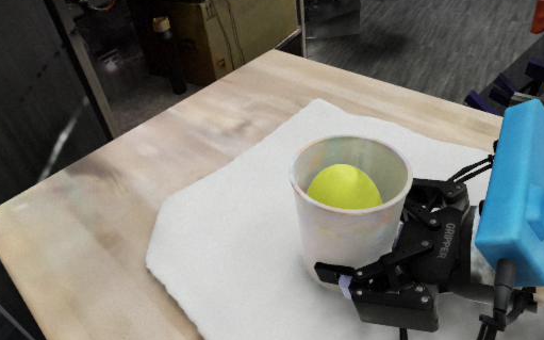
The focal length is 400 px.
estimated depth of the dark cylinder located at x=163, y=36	113.5 centimeters
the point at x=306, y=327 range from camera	35.9 centimeters
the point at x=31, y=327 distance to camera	89.5 centimeters
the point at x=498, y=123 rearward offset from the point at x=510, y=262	35.6 centimeters
